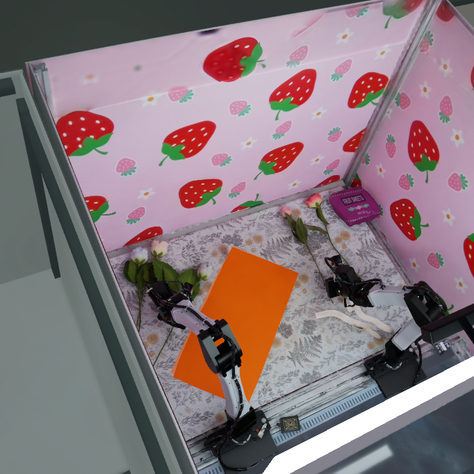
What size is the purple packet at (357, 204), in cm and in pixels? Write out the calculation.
Physical size ≈ 17.5 cm
Edges: (334, 211), (375, 200)
Apparent size = √((375 - 334)² + (211 - 200)²) = 42 px
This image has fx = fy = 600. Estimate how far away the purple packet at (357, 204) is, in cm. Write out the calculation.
Distance = focal length · physical size / apparent size = 600 · 17.5 / 42 = 250.0 cm
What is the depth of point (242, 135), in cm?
205.4
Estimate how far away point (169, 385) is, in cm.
198.9
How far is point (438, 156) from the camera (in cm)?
210.2
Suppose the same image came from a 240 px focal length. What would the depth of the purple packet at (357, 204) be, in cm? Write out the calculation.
Distance = focal length · physical size / apparent size = 240 · 17.5 / 42 = 100.0 cm
